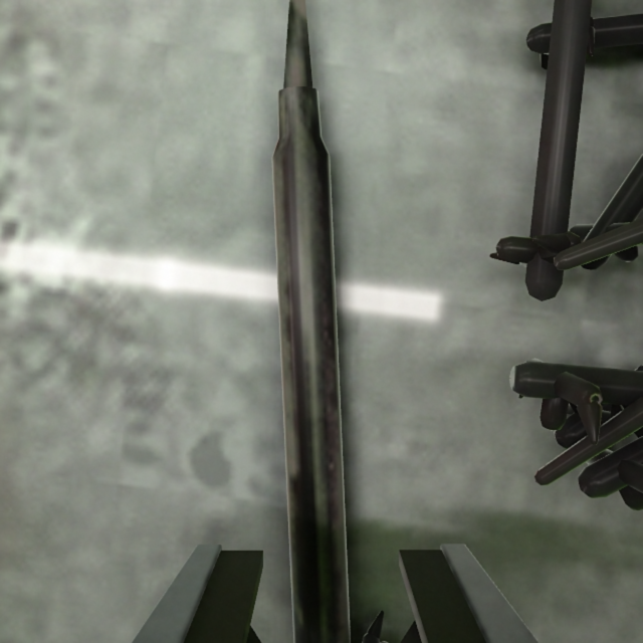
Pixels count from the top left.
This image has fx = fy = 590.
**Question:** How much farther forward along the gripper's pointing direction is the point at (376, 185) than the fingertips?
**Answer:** Around 3.2 cm forward.

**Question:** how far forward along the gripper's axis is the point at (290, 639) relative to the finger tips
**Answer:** It's 3.2 cm.

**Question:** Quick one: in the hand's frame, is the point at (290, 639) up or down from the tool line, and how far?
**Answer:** Move 2.4 cm down.

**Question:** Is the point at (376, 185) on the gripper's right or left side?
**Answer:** For the point at (376, 185), it's right.

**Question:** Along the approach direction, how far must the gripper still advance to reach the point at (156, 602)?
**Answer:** I'd say 3.1 cm.

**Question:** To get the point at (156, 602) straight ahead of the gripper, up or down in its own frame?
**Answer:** Move the gripper down.

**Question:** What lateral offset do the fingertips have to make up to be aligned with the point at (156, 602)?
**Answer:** From here, 4.0 cm left.

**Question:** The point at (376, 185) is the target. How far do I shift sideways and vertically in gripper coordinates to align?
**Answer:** You'd move 1.1 cm right and 8.0 cm up.

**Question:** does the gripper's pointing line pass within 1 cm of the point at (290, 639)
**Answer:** no

